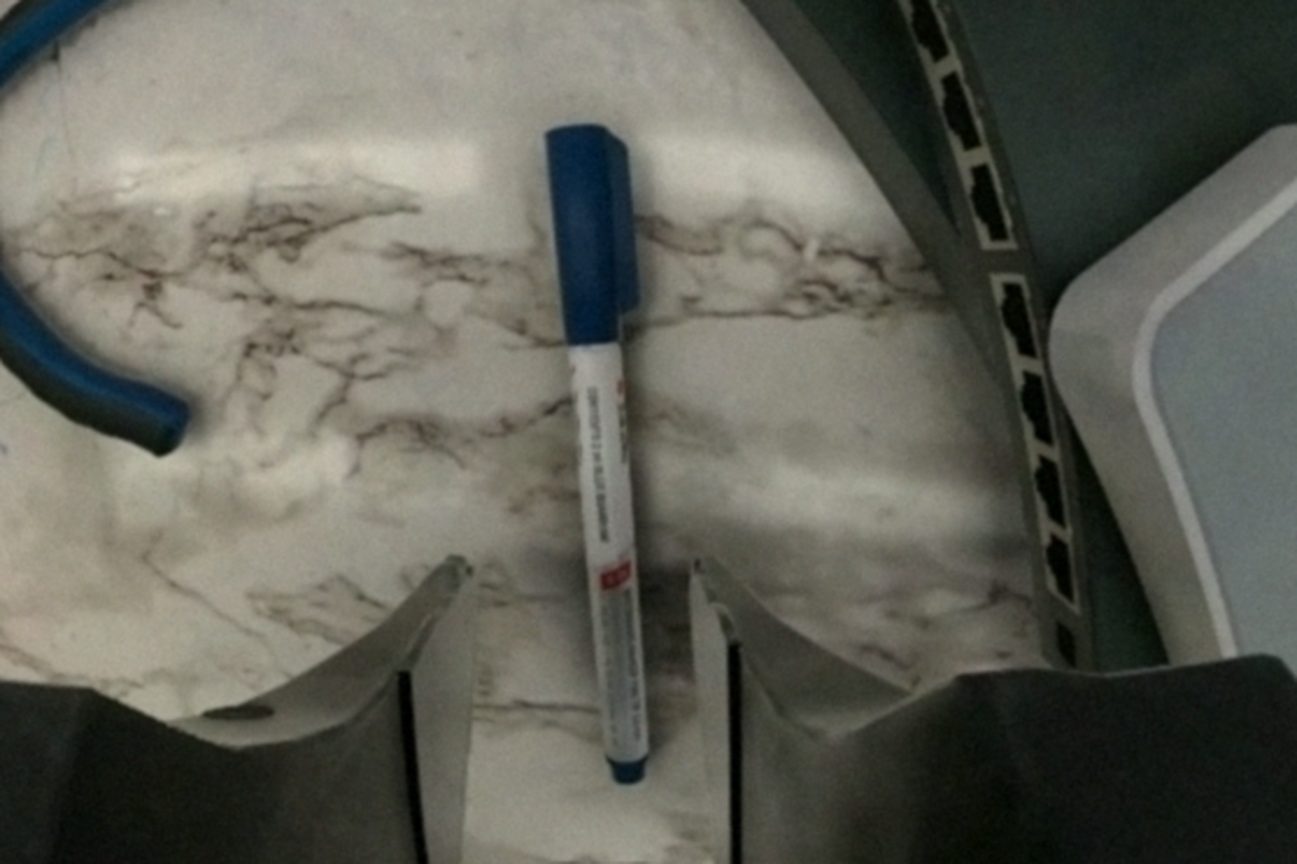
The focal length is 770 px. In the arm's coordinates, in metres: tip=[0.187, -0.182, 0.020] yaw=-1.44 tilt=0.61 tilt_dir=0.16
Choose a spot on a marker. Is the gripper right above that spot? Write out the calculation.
Marker: at (606, 413)
Spot straight below the gripper: (586, 523)
Offset right in the picture ~ 0.005 m
Offset up in the picture ~ 0.023 m
Picture right, in the arm's axes = (cos(yaw), sin(yaw)) = (cos(-1.44), sin(-1.44)) = (0.130, -0.991)
Picture up, in the arm's axes = (-sin(yaw), cos(yaw)) = (0.991, 0.130)
Move = offset right * picture right + offset up * picture up = 0.005 * (0.130, -0.991) + 0.023 * (0.991, 0.130) = (0.023, -0.002) m
Target = tip + move = (0.187, -0.182) + (0.023, -0.002) = (0.210, -0.184) m
Length of the move = sqrt(0.023**2 + (-0.002)**2) = 0.023 m
Lined up (within 0.02 m)? 0.023 >= 0.02, so no
